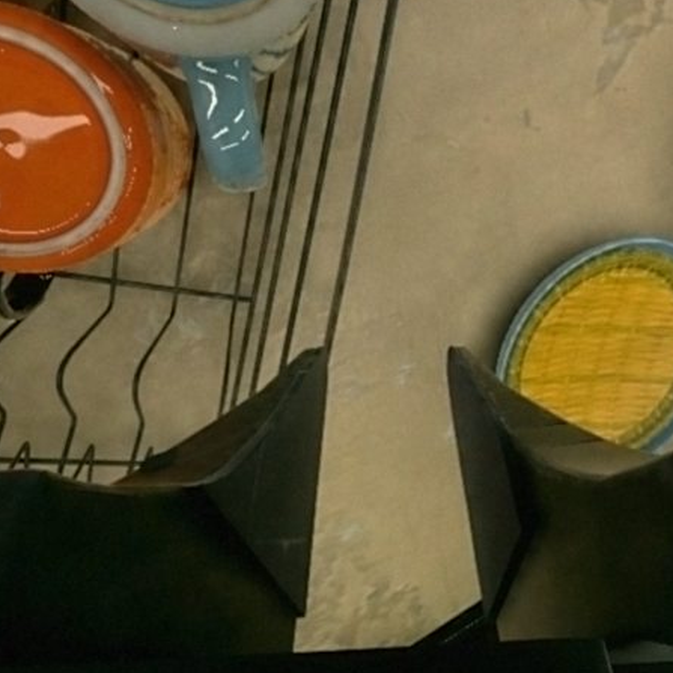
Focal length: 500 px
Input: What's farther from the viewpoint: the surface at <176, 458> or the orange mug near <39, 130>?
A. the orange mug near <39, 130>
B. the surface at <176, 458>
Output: A
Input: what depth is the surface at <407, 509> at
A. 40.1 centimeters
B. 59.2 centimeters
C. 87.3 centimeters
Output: A
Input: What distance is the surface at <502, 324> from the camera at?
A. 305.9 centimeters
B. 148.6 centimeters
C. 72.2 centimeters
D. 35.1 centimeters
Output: D
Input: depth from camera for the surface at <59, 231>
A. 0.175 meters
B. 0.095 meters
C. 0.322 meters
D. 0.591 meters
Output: A
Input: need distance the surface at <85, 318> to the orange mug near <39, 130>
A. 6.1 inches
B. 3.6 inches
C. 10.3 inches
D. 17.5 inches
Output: A
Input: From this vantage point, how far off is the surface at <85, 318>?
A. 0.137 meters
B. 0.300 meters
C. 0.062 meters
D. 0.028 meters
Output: B
